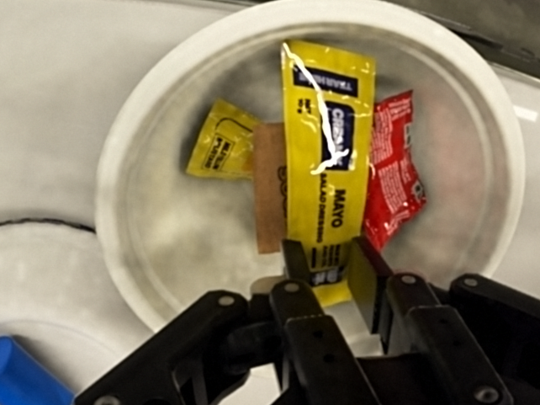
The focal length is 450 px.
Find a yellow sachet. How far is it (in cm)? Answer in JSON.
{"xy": [344, 130], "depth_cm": 14.1}
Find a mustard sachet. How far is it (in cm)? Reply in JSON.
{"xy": [232, 159], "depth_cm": 17.5}
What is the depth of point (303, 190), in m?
0.151
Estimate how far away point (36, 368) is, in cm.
17.7
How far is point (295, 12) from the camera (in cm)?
11.3
